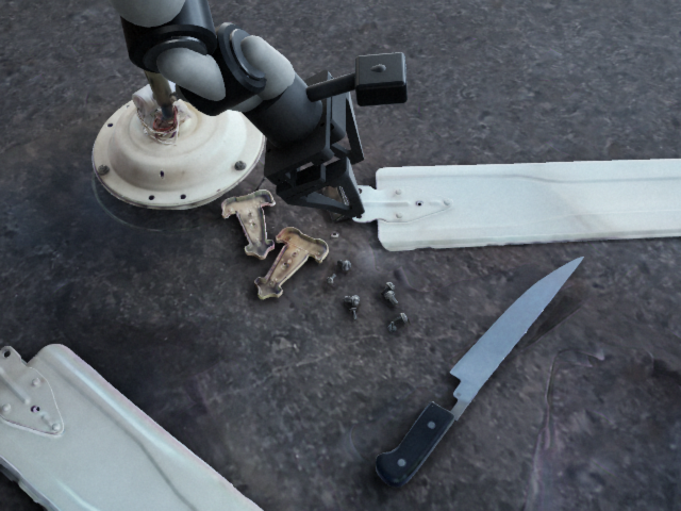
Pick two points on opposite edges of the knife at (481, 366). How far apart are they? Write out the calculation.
Real size ≈ 3.0 cm
Edges: (466, 354), (490, 374)
Apparent size = sqrt((490 - 466)^2 + (374 - 354)^2) = 31 px
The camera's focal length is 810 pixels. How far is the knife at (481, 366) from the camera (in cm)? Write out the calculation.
Depth = focal length * real size / apparent size = 810 * 3.0 / 31 = 78.4 cm
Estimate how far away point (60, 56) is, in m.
1.088
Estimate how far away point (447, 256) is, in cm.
84.9
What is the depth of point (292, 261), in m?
0.849
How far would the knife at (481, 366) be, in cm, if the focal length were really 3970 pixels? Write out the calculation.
Depth = focal length * real size / apparent size = 3970 * 3.0 / 31 = 384.2 cm
